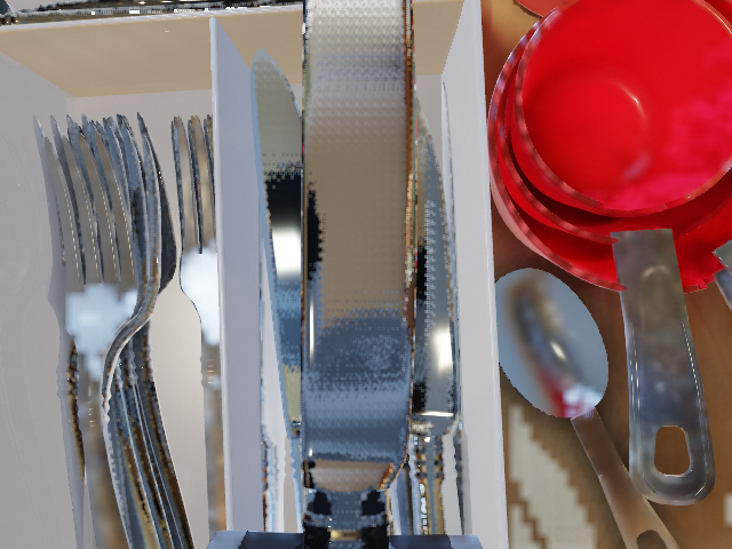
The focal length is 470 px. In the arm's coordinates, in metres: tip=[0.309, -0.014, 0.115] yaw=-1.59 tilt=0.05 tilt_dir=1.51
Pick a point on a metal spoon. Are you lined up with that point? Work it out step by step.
Metal spoon: pixel (541, 343)
Spot straight below the gripper: (366, 431)
Gap right in the image ≈ 0.062 m
Gap up in the image ≈ 0.029 m
Image right, in the arm's axes = (cos(yaw), sin(yaw)) = (cos(-1.59), sin(-1.59)) = (-0.019, -1.000)
Image up, in the arm's axes = (-sin(yaw), cos(yaw)) = (1.000, -0.019)
Move = gap right * image right + gap up * image up = 0.062 * (-0.019, -1.000) + 0.029 * (1.000, -0.019) = (0.028, -0.063) m
New position = tip + move = (0.309, -0.014) + (0.028, -0.063) = (0.337, -0.077) m
Distance to move = sqrt(0.028^2 + (-0.063)^2) = 0.069 m
Lined up (within 0.02 m)? 0.069 >= 0.02, so no
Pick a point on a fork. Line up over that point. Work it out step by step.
Fork: pixel (89, 319)
Spot straight below the gripper: (366, 431)
Gap right in the image ≈ -0.087 m
Gap up in the image ≈ 0.035 m
Image right, in the arm's axes = (cos(yaw), sin(yaw)) = (cos(-1.59), sin(-1.59)) = (-0.019, -1.000)
Image up, in the arm's axes = (-sin(yaw), cos(yaw)) = (1.000, -0.019)
Move = gap right * image right + gap up * image up = -0.087 * (-0.019, -1.000) + 0.035 * (1.000, -0.019) = (0.037, 0.086) m
New position = tip + move = (0.309, -0.014) + (0.037, 0.086) = (0.346, 0.072) m
Distance to move = sqrt(0.037^2 + 0.086^2) = 0.094 m
Lined up already (within 0.02 m)? 0.094 >= 0.02, so no
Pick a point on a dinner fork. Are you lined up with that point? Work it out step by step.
Dinner fork: pixel (138, 320)
Spot straight below the gripper: (366, 431)
Gap right in the image ≈ -0.072 m
Gap up in the image ≈ 0.036 m
Image right, in the arm's axes = (cos(yaw), sin(yaw)) = (cos(-1.59), sin(-1.59)) = (-0.019, -1.000)
Image up, in the arm's axes = (-sin(yaw), cos(yaw)) = (1.000, -0.019)
Move = gap right * image right + gap up * image up = -0.072 * (-0.019, -1.000) + 0.036 * (1.000, -0.019) = (0.037, 0.071) m
New position = tip + move = (0.309, -0.014) + (0.037, 0.071) = (0.346, 0.057) m
Distance to move = sqrt(0.037^2 + 0.071^2) = 0.080 m
Lined up (within 0.02 m)? 0.080 >= 0.02, so no
